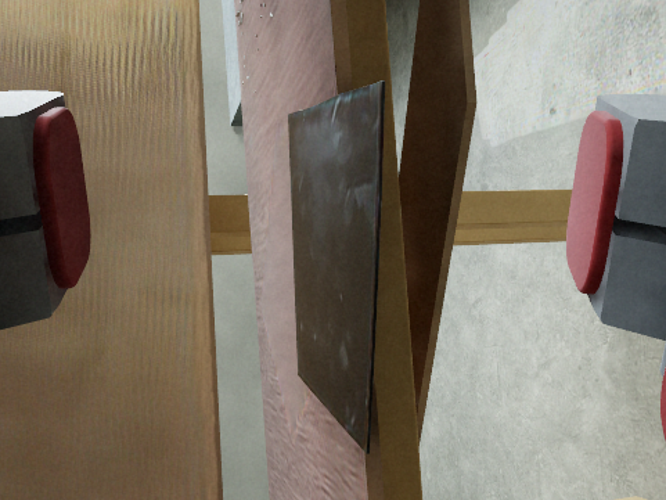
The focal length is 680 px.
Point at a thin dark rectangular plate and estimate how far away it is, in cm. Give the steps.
Pixel: (337, 362)
Edge pixels: (336, 95), (336, 419)
Apparent size = 419 - 95 = 324 px
True size ≈ 10.0 cm
Distance = focal length × true size / apparent size = 680 × 10.0 / 324 = 21.0 cm
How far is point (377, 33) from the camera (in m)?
0.290
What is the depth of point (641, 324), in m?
0.112
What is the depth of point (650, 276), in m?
0.108
